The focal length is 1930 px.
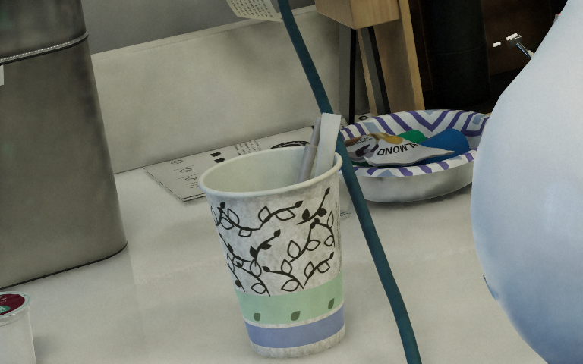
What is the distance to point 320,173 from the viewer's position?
1.189 metres

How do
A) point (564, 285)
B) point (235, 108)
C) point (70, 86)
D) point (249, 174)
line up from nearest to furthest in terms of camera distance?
point (564, 285), point (249, 174), point (70, 86), point (235, 108)

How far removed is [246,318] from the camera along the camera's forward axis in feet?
3.927

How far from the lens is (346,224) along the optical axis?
4.648 ft

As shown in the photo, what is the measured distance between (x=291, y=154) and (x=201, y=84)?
433mm

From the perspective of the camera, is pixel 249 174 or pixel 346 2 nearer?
pixel 249 174

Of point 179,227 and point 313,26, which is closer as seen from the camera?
point 179,227

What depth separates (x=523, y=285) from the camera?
53.7cm

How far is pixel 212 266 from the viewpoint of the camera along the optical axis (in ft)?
4.507

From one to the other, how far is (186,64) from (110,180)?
0.236m

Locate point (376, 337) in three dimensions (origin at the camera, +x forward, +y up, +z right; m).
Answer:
(1.198, -0.097, 0.052)

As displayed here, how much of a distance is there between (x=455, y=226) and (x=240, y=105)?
340 millimetres

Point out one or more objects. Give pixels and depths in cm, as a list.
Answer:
- grey flat panel (345,104): 165.1 cm
- black cylinder (463,79): 161.2 cm
- pouch (399,148): 142.6 cm
- patterned paper coffee cup (292,281): 116.7 cm
- blue cable (341,148): 126.9 cm

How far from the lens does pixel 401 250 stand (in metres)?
1.343

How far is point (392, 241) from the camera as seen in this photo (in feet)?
4.476

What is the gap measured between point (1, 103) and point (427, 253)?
1.044 ft

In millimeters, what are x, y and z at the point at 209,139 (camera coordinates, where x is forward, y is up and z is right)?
(1656, 37, -71)

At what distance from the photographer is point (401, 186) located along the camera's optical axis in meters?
1.421
